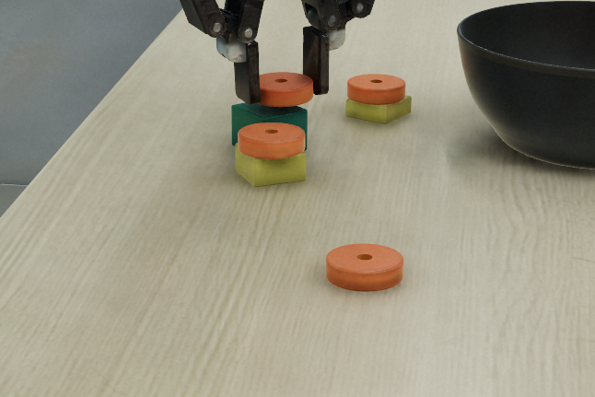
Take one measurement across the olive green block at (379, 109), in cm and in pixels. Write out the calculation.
Real span ≈ 4.2 cm
Endpoints: (345, 112), (410, 108)
Span in the image = √((410 - 345)² + (112 - 108)²) = 65 px
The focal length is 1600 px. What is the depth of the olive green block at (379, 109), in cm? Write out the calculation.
Distance = focal length · real span / span in the image = 1600 · 4.2 / 65 = 103.4 cm
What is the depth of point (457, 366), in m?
0.668
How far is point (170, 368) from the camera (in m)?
0.660
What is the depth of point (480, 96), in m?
0.920
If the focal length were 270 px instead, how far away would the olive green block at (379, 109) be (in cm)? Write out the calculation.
Distance = focal length · real span / span in the image = 270 · 4.2 / 65 = 17.4 cm
